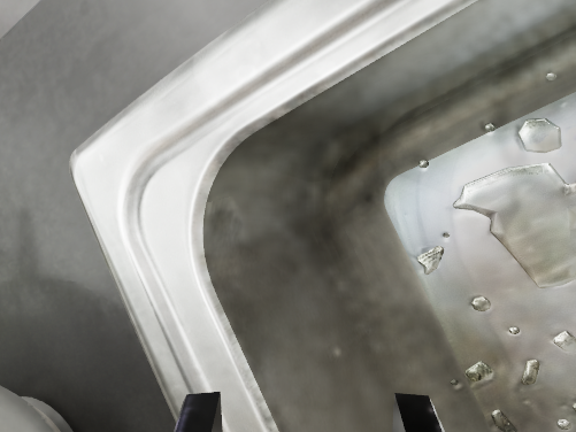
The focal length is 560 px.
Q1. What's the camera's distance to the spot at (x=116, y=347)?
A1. Maybe 24.5 centimeters.

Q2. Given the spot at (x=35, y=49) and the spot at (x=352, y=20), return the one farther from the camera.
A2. The spot at (x=35, y=49) is the farther one.

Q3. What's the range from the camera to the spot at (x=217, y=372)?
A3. Somewhere near 21.9 centimeters.

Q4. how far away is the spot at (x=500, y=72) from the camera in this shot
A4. Roughly 25.4 centimeters from the viewpoint.

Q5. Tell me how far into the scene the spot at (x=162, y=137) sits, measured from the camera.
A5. 20.7 centimeters.

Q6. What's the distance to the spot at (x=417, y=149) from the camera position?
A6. Its depth is about 28.7 centimeters.

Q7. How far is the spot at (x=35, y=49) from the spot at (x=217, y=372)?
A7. approx 15.2 centimeters

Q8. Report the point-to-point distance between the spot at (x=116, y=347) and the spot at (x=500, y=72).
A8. roughly 21.1 centimeters

